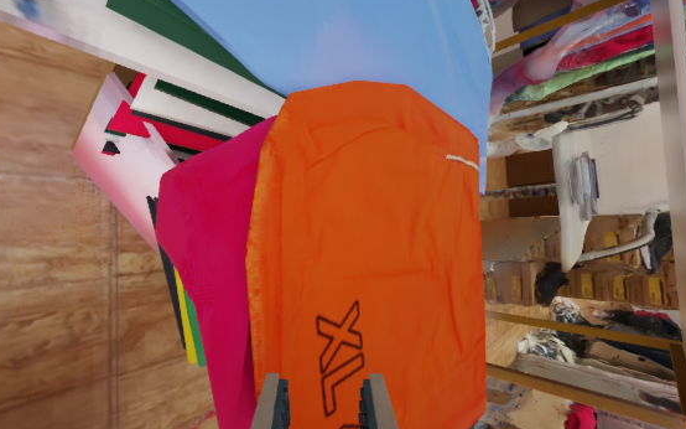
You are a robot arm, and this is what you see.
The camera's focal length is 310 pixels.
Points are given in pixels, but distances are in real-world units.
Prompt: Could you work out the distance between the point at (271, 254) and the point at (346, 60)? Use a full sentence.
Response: The actual distance between the point at (271, 254) and the point at (346, 60) is close to 135 millimetres.

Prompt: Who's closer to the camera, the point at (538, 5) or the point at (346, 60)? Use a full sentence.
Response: Comparing how far the point at (538, 5) and the point at (346, 60) are from the camera, the nearer is the point at (346, 60).

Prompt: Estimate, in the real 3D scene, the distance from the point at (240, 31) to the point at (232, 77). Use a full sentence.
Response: The point at (240, 31) and the point at (232, 77) are 83 millimetres apart.

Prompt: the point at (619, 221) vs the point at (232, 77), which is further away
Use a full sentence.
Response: Between the point at (232, 77) and the point at (619, 221), the one that lies farther from the camera is the point at (619, 221).

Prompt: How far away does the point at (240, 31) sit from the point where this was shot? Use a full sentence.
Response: From the viewpoint of this photo, the point at (240, 31) is 145 millimetres away.

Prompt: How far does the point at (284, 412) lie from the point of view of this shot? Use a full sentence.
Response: The z-distance from the camera to the point at (284, 412) is 87 millimetres.

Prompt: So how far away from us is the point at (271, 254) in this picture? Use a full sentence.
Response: From the lens, the point at (271, 254) is about 153 millimetres away.

